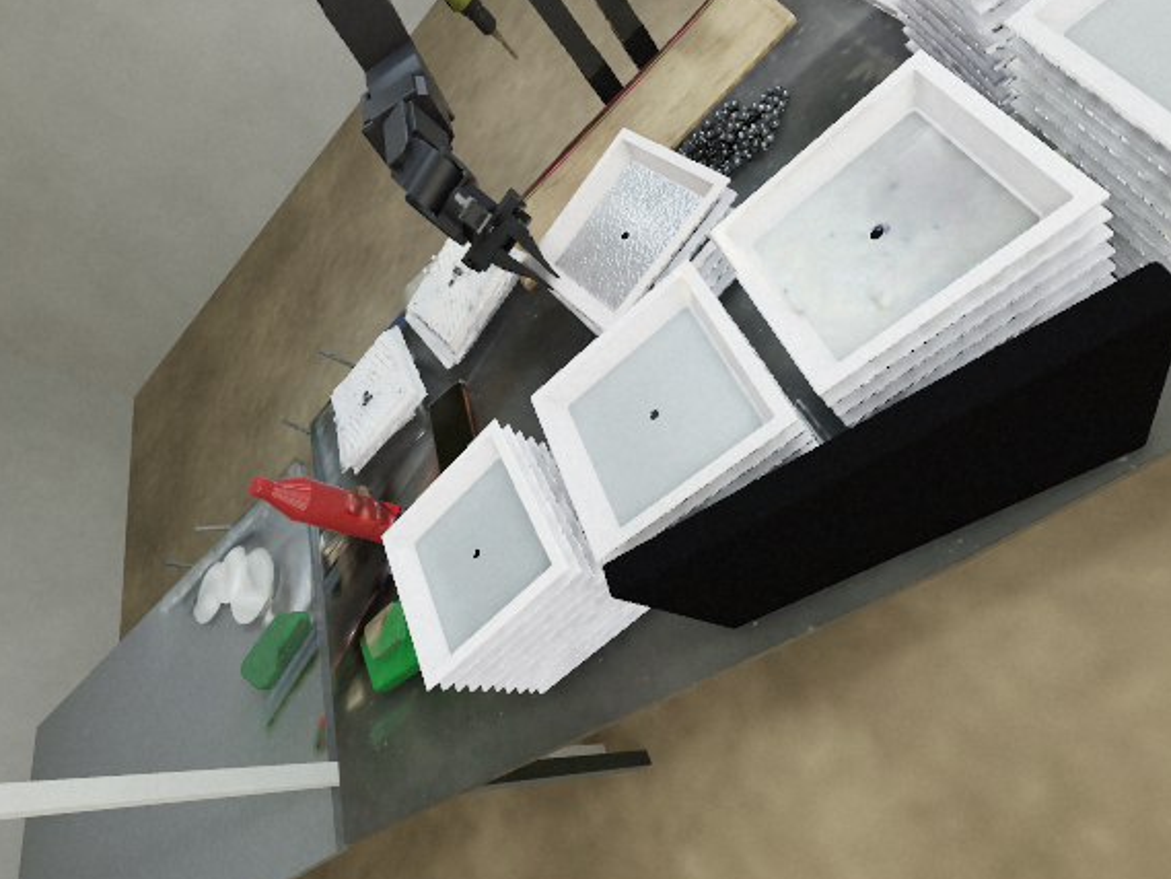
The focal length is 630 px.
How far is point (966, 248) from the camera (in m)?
0.441
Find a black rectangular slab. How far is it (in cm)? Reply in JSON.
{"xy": [918, 495], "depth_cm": 45.8}
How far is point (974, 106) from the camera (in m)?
0.442
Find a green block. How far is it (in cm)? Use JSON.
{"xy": [289, 637], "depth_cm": 117.4}
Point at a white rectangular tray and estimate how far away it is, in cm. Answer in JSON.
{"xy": [639, 235], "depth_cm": 73.4}
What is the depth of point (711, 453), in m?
0.520
